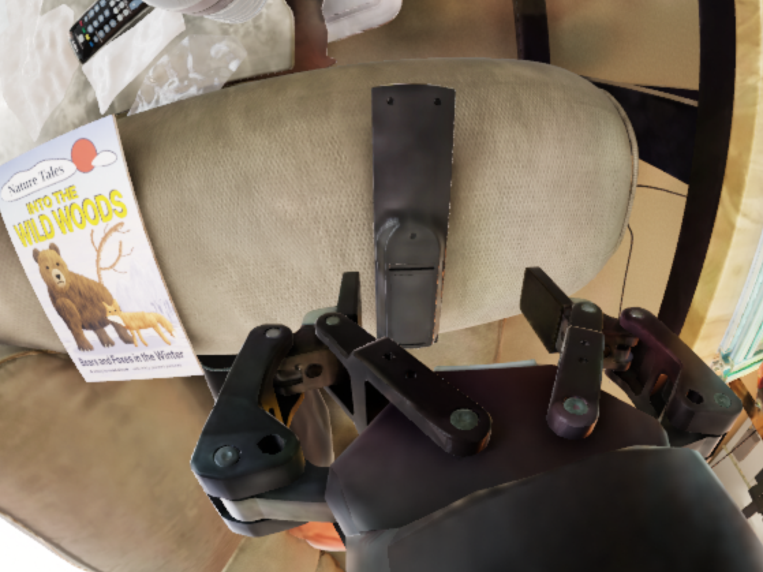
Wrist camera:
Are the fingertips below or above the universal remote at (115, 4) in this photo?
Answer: Below.
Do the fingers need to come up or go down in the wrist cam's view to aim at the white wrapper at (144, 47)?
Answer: Up.
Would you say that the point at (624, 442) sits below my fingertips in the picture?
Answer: Yes.
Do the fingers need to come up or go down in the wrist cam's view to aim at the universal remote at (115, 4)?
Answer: Up.
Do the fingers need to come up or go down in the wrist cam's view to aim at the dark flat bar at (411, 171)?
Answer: Up.
